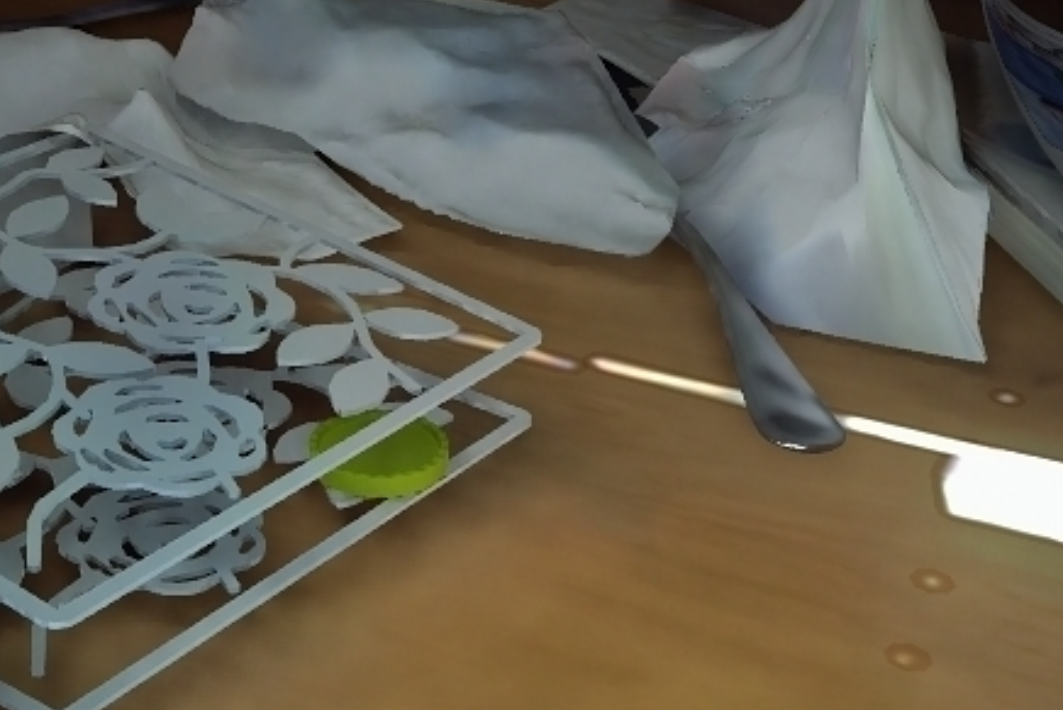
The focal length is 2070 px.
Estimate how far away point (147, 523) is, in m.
0.444
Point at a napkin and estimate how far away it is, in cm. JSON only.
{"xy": [301, 47], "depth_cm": 63.9}
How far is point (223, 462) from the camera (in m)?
0.422
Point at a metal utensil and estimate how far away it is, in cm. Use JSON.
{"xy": [798, 420], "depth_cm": 52.9}
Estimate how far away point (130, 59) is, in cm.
62.2
